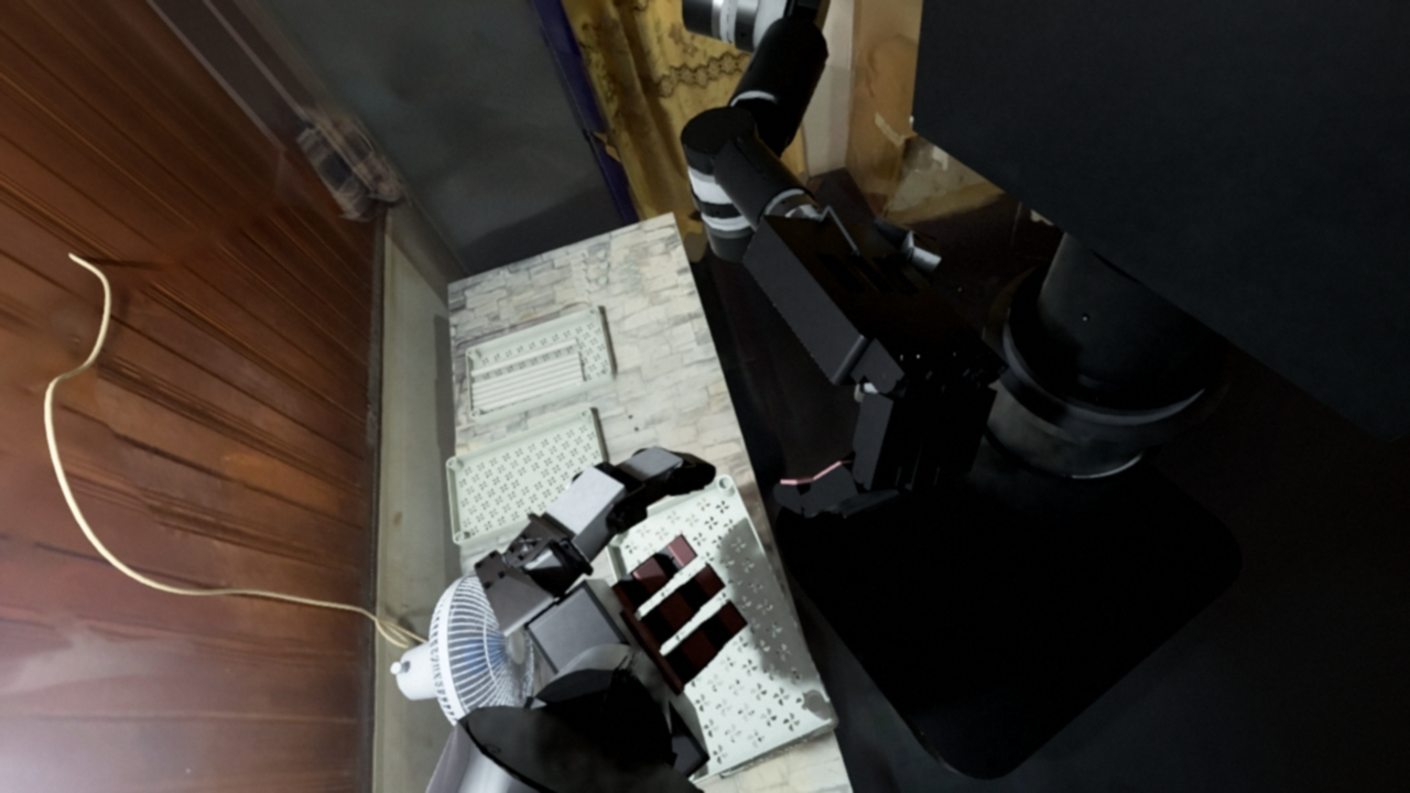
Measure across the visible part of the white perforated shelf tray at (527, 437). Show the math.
Real span: about 26.9 cm
Opposite edges: (450, 506), (603, 449)
Apparent span = sqrt((603 - 450)^2 + (506 - 449)^2) = 163 px
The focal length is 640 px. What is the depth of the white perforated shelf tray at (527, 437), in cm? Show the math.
Distance = focal length * real span / apparent span = 640 * 26.9 / 163 = 105.6 cm
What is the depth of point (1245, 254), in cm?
28.1
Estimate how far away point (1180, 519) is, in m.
1.047
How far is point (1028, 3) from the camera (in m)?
0.297
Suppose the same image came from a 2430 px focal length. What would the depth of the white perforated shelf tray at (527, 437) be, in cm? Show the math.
Distance = focal length * real span / apparent span = 2430 * 26.9 / 163 = 401.0 cm
